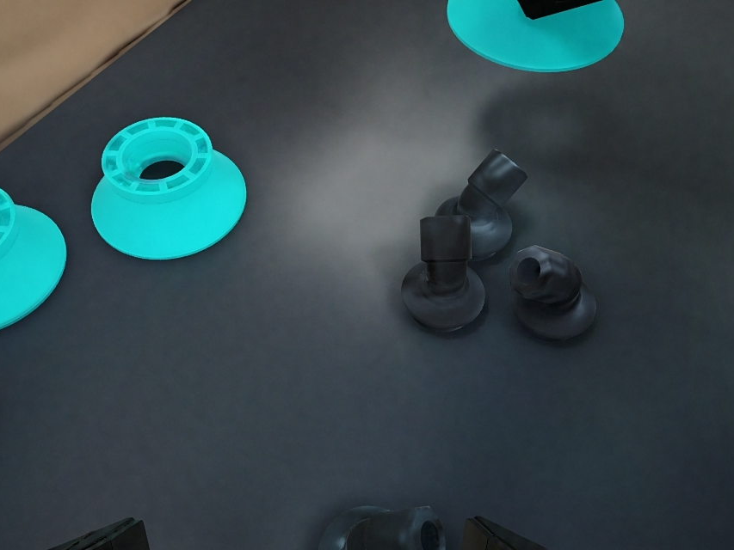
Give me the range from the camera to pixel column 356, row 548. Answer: About 19.3 centimeters
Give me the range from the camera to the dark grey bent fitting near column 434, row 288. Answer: About 25.3 centimeters
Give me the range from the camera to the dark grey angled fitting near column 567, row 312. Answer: About 25.4 centimeters
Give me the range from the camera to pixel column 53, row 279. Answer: About 27.1 centimeters
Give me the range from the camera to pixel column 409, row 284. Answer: About 26.3 centimeters
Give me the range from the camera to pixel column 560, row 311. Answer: About 25.4 centimeters
